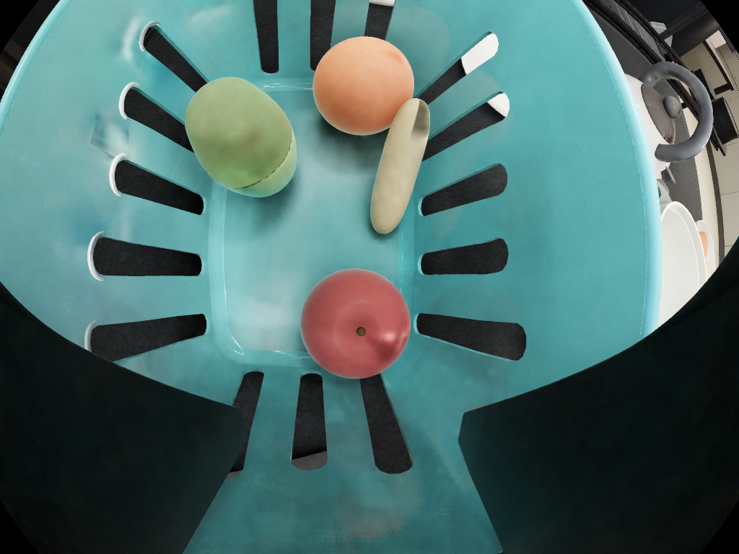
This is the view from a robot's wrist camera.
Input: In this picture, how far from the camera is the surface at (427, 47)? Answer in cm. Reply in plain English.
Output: From the viewpoint of this photo, the surface at (427, 47) is 13 centimeters away.
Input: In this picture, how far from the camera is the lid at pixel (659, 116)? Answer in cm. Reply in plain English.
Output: From the viewpoint of this photo, the lid at pixel (659, 116) is 13 centimeters away.
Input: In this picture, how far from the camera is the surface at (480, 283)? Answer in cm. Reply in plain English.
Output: From the viewpoint of this photo, the surface at (480, 283) is 12 centimeters away.
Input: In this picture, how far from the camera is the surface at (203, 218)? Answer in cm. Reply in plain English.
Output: From the viewpoint of this photo, the surface at (203, 218) is 14 centimeters away.
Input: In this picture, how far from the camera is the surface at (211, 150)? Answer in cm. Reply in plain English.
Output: From the viewpoint of this photo, the surface at (211, 150) is 10 centimeters away.
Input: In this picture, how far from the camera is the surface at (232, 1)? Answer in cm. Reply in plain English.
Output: From the viewpoint of this photo, the surface at (232, 1) is 9 centimeters away.
